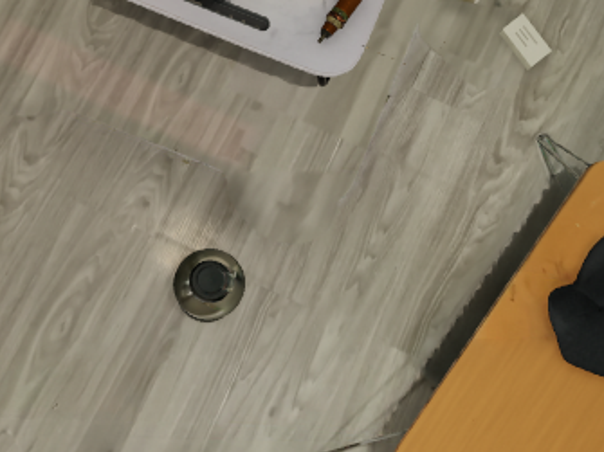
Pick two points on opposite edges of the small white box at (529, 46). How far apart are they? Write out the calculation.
Physical span ≈ 9.0 cm
Edges: (510, 22), (540, 61)
Span in pixels = √((540 − 510)² + (61 − 22)²) = 49 px
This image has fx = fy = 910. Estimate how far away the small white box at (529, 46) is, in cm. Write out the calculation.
Distance from the camera = focal length × physical span / span in pixels = 910 × 9.0 / 49 = 167.1 cm
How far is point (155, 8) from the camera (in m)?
1.413
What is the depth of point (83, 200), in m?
1.618
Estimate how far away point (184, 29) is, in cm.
166.9
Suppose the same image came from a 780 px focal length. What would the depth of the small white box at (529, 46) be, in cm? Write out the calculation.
Distance from the camera = focal length × physical span / span in pixels = 780 × 9.0 / 49 = 143.3 cm
